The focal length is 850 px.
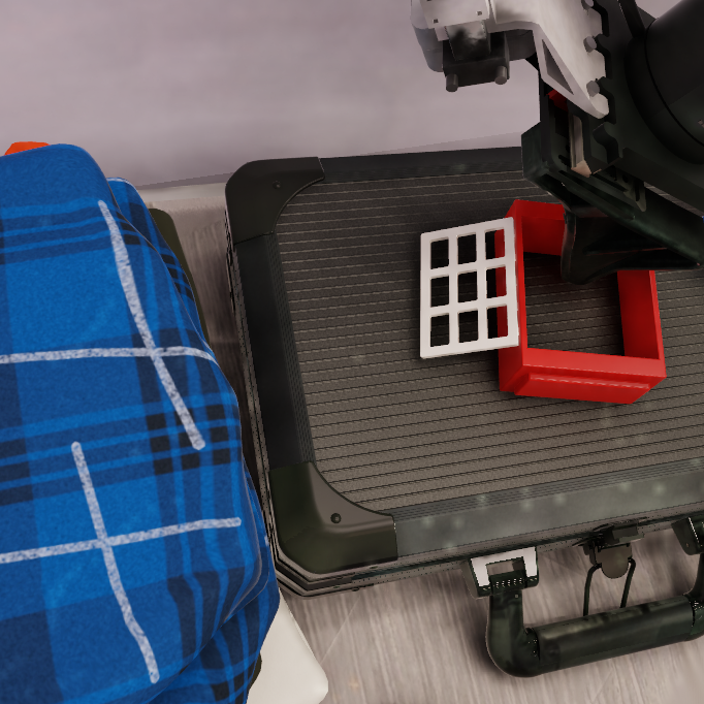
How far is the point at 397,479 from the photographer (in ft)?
1.24

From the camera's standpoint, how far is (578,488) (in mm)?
383

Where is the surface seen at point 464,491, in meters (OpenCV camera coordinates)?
(0.051, 0.063, 0.377)

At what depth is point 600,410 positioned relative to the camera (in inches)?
15.77

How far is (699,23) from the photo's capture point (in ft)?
0.92

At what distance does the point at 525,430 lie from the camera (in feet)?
1.29

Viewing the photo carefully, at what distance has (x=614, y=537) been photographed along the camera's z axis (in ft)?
1.33

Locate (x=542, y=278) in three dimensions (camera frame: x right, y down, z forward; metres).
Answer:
(0.097, -0.038, 0.425)

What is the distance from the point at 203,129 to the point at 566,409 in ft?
0.93

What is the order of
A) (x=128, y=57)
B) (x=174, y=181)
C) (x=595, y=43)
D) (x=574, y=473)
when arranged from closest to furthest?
(x=595, y=43), (x=574, y=473), (x=128, y=57), (x=174, y=181)

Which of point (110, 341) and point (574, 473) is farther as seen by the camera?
point (574, 473)

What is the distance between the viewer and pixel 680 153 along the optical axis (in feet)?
1.01

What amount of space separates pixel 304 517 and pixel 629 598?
8.28 inches

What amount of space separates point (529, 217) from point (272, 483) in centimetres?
17.2

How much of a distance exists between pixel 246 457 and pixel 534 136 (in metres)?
0.24

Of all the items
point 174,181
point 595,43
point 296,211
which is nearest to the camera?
point 595,43

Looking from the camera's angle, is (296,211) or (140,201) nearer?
(140,201)

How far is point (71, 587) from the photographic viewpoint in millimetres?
281

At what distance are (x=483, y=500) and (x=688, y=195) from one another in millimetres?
157

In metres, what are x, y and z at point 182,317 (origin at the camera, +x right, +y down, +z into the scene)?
(-0.062, -0.013, 0.316)

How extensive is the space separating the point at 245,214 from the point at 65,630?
0.22 metres

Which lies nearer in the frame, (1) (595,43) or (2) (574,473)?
(1) (595,43)

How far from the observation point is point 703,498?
39.5 cm
